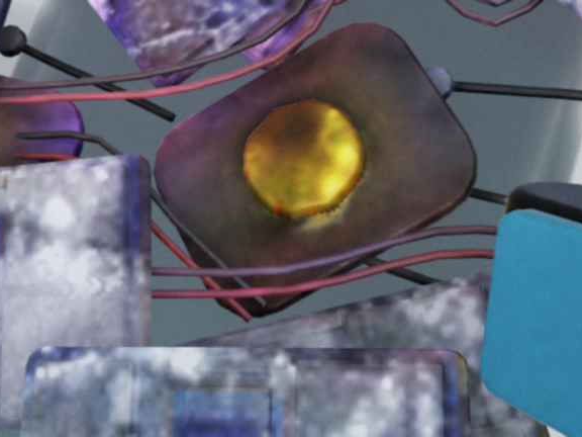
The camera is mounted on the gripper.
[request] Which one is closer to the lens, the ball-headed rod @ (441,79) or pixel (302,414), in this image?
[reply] pixel (302,414)
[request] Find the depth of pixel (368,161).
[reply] 14.7 cm
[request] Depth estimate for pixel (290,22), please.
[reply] 16.3 cm
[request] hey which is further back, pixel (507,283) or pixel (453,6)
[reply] pixel (453,6)
